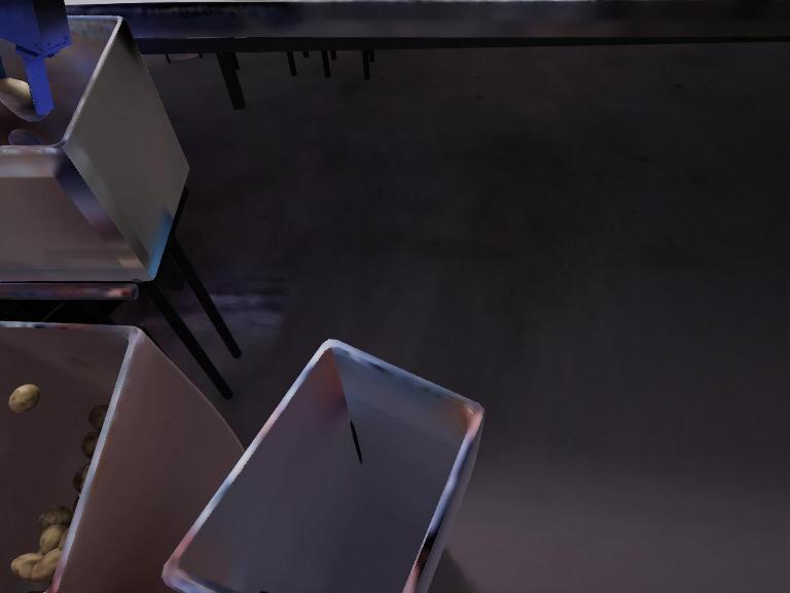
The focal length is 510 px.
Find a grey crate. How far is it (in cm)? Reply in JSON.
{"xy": [357, 429], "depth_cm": 74.7}
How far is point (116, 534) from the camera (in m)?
0.51
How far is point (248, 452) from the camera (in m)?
0.47
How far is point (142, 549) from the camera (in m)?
0.56
